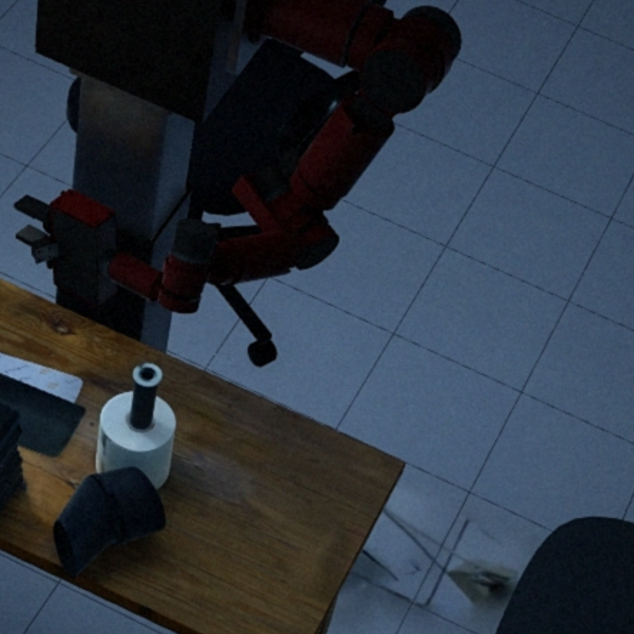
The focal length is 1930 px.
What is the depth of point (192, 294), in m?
2.612
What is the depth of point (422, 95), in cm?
264.7
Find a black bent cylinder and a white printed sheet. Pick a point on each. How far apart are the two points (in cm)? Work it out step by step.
Black bent cylinder: pixel (92, 508), depth ≈ 260.3 cm
White printed sheet: pixel (20, 371), depth ≈ 284.7 cm
Difference in the image plane ≈ 22.4 cm
Depth difference = 284.7 - 260.3 = 24.4 cm
Distance = √(difference in the image plane² + depth difference²) = √(22.4² + 24.4²) = 33.1 cm
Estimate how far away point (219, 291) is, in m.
3.995
